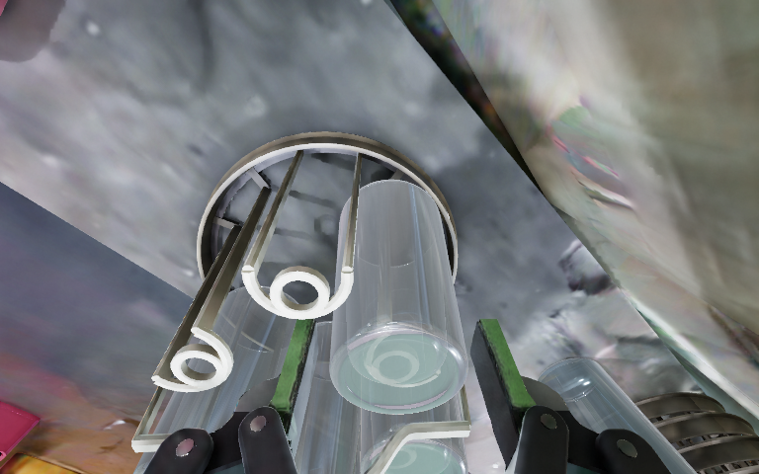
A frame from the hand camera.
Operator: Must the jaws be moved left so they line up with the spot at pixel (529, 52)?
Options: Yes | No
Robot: No
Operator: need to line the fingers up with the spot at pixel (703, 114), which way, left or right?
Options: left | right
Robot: right
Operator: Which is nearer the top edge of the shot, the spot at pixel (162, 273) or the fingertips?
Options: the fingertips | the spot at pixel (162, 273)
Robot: the spot at pixel (162, 273)
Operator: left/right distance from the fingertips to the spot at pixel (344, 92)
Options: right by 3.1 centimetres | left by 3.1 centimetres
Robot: left by 3.1 centimetres
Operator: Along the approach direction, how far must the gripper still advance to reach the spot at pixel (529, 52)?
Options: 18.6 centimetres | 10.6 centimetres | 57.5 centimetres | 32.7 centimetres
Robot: 32.7 centimetres
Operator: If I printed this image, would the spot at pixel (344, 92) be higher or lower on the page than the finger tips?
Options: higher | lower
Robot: higher
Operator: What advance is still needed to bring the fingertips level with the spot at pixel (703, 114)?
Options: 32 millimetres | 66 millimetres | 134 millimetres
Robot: 134 millimetres
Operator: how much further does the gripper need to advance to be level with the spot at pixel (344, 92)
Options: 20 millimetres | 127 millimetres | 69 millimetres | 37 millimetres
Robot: 127 millimetres
